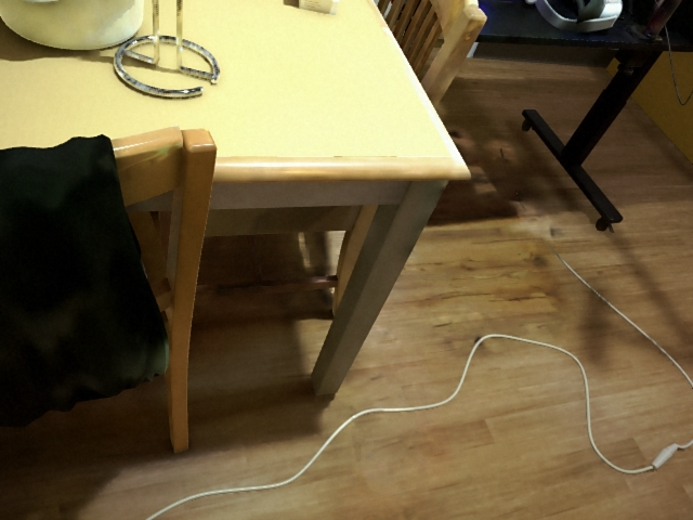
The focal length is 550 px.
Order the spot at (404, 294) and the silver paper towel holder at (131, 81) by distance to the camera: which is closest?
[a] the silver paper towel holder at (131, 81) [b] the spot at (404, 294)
a
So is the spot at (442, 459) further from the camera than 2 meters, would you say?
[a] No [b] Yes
a
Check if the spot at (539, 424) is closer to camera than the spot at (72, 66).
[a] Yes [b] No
b
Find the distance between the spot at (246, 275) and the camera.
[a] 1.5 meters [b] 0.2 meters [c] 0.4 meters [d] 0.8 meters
a
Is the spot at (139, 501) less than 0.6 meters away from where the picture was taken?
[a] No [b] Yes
a
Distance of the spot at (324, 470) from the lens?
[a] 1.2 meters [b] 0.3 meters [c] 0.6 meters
a
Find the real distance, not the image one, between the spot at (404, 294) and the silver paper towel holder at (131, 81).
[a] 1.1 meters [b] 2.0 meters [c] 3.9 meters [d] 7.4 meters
a
